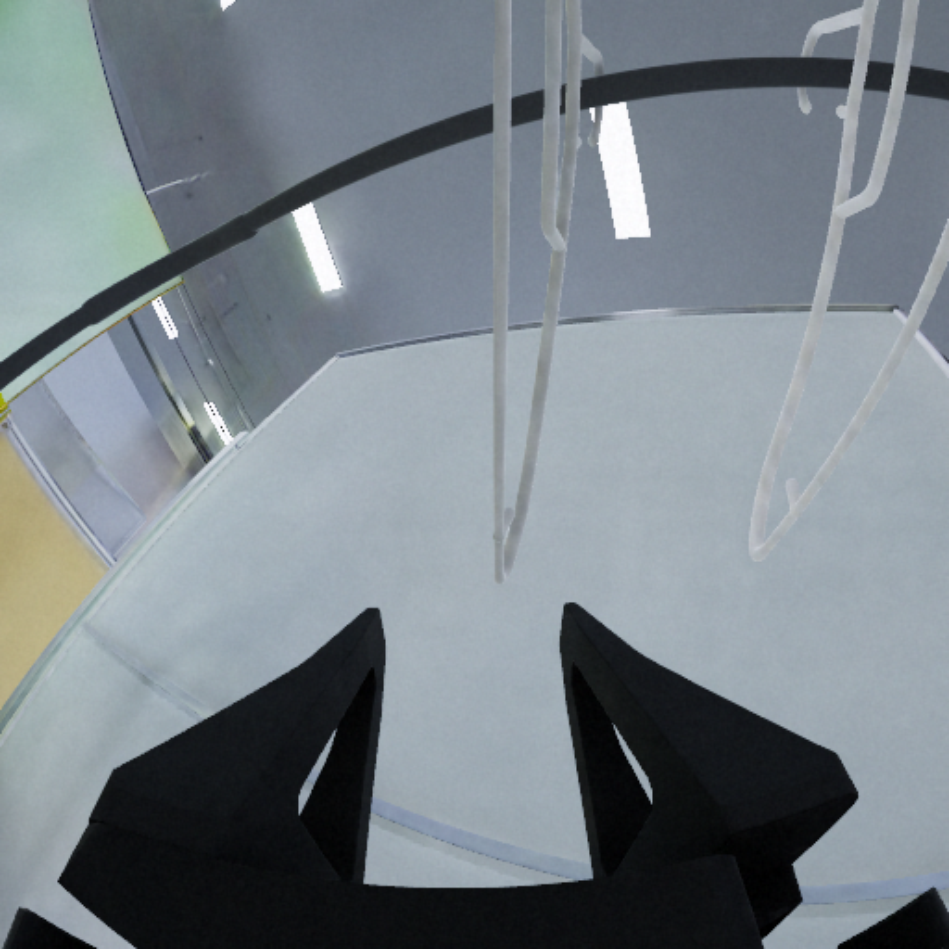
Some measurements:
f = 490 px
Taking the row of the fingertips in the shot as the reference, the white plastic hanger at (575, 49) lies above it.
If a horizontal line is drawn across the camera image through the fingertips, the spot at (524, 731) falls below it.
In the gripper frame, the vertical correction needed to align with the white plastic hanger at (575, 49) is 17.7 cm up.
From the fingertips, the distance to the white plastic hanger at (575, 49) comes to 21.3 cm.
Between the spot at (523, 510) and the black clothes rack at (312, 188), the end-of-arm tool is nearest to the spot at (523, 510).
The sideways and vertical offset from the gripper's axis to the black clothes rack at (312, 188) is 11.1 cm left and 14.4 cm up.
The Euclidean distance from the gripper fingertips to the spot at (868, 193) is 18.7 cm.
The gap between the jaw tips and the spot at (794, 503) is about 12.0 cm.
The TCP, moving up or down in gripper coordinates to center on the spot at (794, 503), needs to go 1.0 cm up.
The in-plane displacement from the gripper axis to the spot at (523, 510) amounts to 2.5 cm right and 2.7 cm down.
